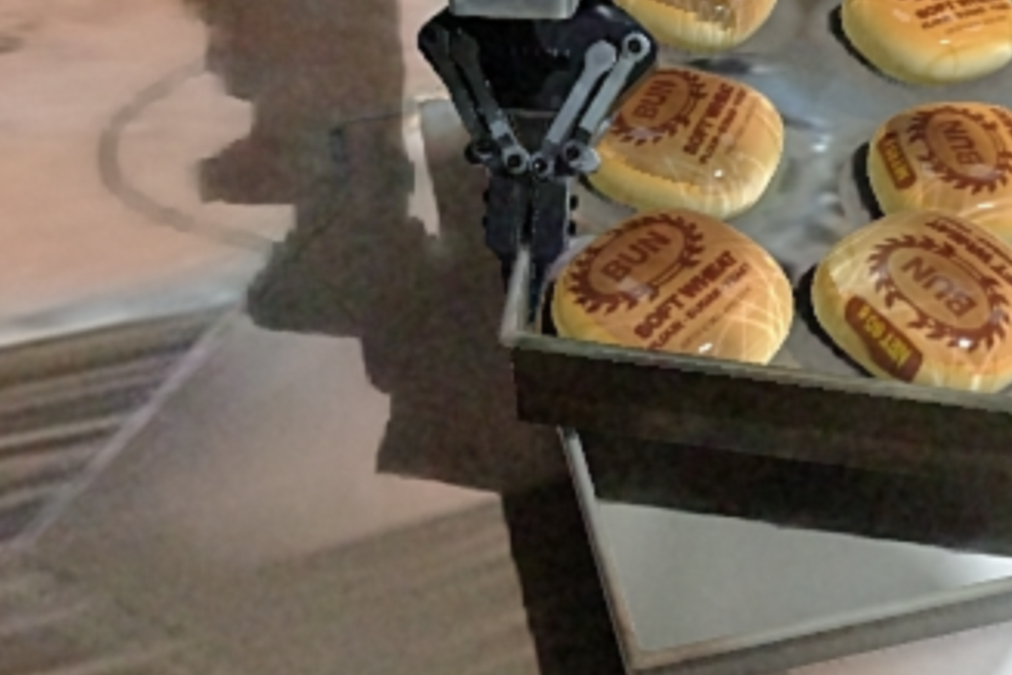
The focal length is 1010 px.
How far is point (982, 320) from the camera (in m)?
0.418
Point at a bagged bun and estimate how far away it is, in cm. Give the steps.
Location: (945, 286)
Edge pixels: (860, 229), (1011, 380)
Size in the image = √((1011 - 860)² + (380 - 229)²) = 214 px
True size ≈ 9.1 cm
Distance from the camera = focal length × true size / size in the image = 1010 × 9.1 / 214 = 42.9 cm
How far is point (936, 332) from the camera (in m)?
0.416
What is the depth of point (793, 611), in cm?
43.8
